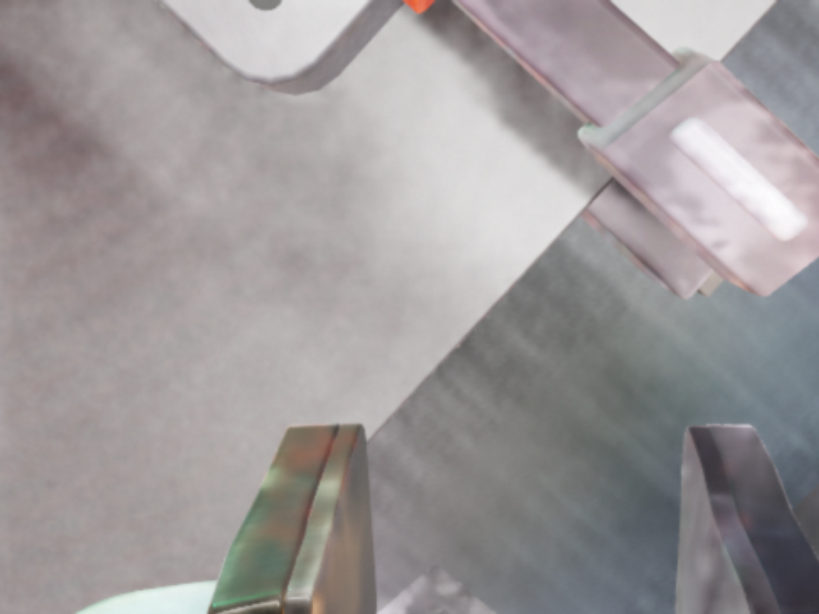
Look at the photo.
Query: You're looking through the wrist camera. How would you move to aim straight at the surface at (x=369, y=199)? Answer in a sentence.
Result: Pointing the fingers straight at the surface at (x=369, y=199) calls for a shift of 2.6 centimetres to the left and 1.1 centimetres up.
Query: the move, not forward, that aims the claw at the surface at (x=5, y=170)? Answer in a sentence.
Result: To point right at the surface at (x=5, y=170), I need to shift 8.5 centimetres to the left and 1.6 centimetres up.
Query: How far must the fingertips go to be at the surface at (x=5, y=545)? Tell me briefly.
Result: Distance from the fingertips to the surface at (x=5, y=545): 12.9 centimetres.
